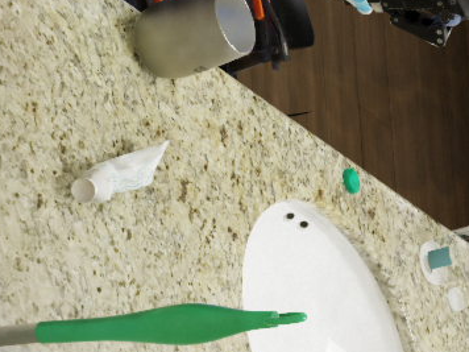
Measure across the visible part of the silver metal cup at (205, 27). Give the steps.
Real size ≈ 13.0 cm
Edge pixels: (137, 51), (250, 13)
Apparent size = √((250 − 137)² + (51 − 13)²) = 119 px
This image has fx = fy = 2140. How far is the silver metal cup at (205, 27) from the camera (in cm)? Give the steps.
Depth = focal length × real size / apparent size = 2140 × 13.0 / 119 = 233.8 cm
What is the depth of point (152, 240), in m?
2.213
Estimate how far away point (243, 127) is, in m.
2.454
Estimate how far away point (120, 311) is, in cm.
212.5
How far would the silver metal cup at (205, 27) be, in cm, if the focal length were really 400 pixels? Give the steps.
Depth = focal length × real size / apparent size = 400 × 13.0 / 119 = 43.7 cm
